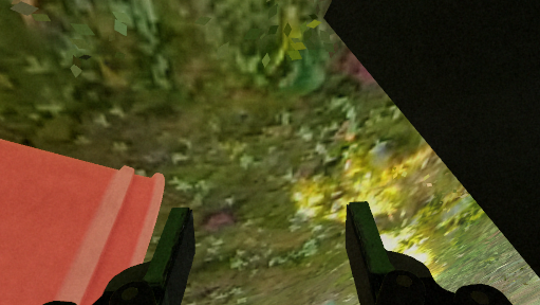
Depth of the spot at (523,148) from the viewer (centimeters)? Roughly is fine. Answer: About 21cm
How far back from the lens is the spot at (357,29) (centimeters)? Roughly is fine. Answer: About 33cm
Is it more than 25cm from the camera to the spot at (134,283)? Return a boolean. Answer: False
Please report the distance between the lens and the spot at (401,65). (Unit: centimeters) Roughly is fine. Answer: About 29cm
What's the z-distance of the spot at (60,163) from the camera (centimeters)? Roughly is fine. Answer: About 37cm
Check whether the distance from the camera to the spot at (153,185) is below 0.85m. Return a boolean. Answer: True
